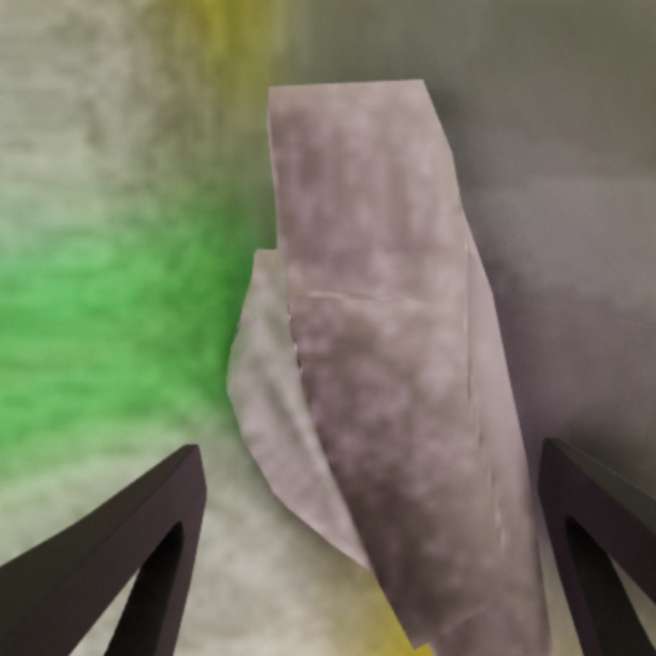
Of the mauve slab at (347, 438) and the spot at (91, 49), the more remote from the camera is the spot at (91, 49).
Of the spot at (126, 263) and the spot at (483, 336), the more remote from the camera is the spot at (126, 263).
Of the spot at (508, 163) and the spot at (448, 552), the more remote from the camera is the spot at (508, 163).
